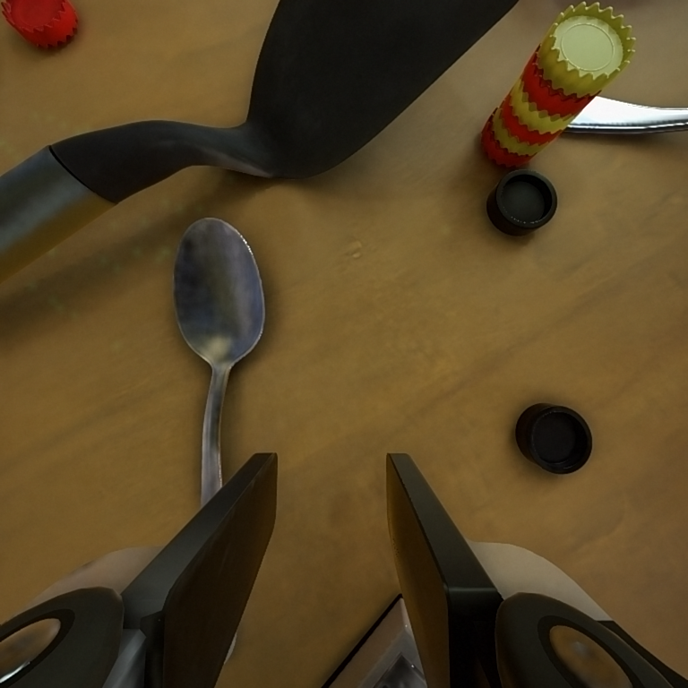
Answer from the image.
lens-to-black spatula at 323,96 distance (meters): 0.091
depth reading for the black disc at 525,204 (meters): 0.103
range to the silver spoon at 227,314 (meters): 0.098
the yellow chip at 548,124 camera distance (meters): 0.089
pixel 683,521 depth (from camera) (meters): 0.097
